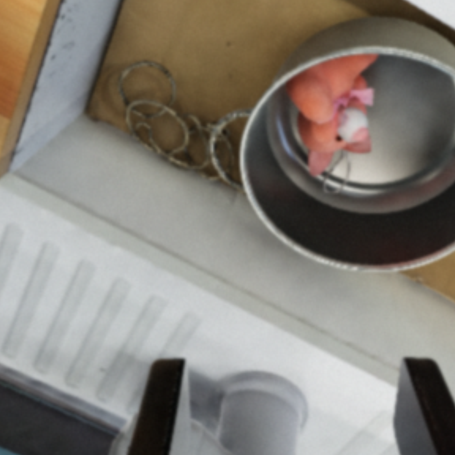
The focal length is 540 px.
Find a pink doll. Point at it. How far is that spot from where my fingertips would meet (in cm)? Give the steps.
Where the fingertips would meet: at (293, 378), depth ≈ 12.1 cm
Pink doll: at (327, 94), depth ≈ 23.6 cm
Ahead = object depth - fingertip depth = 23.6 - 12.1 = 11.5 cm
Right of the fingertips ≈ 2.3 cm
Down from the fingertips ≈ -8.3 cm
Straight-line distance = √(ahead² + right² + down²) = √(11.5² + 2.3² + (-8.3)²) = 14.4 cm
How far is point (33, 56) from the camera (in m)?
0.21
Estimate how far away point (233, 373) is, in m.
0.27
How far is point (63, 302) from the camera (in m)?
0.27
